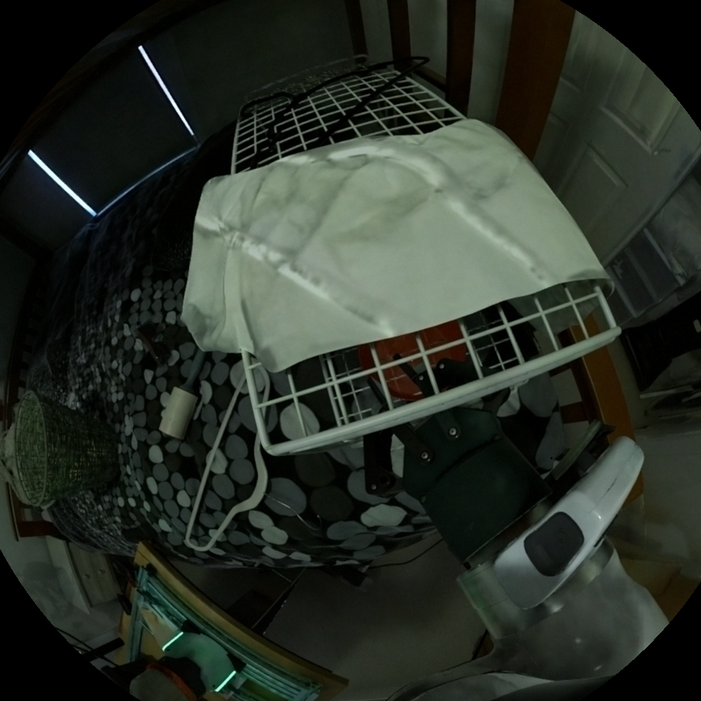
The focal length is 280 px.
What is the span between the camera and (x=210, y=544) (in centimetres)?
42.8

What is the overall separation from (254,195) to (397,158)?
0.12m

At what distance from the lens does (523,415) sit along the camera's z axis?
415 mm

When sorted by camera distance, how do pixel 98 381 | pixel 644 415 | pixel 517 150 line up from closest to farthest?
pixel 517 150 → pixel 98 381 → pixel 644 415

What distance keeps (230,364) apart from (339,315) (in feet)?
1.56

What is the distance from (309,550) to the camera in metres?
0.50

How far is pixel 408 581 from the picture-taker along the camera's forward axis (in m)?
0.97

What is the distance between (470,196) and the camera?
0.522ft

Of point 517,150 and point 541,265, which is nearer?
point 541,265

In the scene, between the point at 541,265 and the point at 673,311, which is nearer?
the point at 541,265

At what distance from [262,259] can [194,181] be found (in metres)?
0.69

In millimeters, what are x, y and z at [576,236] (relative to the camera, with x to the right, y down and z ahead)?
(149, -77, 133)

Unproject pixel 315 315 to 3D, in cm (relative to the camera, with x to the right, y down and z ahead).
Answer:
(-1.9, -1.9, 15.2)

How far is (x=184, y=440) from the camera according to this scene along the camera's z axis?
540 millimetres

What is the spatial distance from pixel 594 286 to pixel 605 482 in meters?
0.14

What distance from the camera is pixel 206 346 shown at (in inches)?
8.51

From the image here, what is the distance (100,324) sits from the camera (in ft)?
2.29
